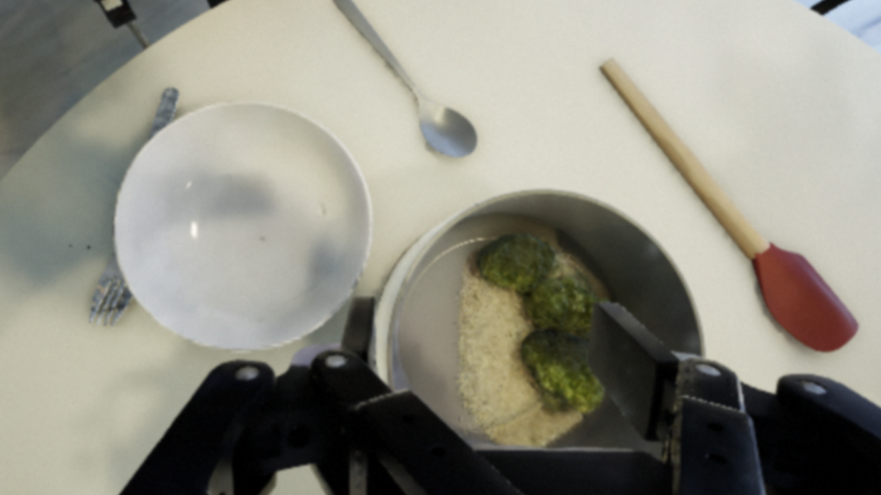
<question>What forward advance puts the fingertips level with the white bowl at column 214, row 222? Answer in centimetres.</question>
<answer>About 23.7 centimeters</answer>
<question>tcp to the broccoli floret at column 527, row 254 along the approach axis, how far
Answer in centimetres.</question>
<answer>About 21.8 centimeters</answer>
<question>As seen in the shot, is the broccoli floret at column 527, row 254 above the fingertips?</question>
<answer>Yes</answer>
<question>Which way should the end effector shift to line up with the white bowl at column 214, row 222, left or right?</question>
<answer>Left</answer>
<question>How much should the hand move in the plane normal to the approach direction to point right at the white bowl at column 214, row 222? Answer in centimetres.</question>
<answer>Left 16.6 centimeters, then down 3.1 centimeters</answer>
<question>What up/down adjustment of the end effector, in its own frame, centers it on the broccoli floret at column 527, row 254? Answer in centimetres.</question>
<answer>Down 5.0 centimeters</answer>
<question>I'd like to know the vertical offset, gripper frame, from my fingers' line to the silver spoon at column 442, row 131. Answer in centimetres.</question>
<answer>Up 3.6 centimeters</answer>
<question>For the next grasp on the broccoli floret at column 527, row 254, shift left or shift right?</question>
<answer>Right</answer>
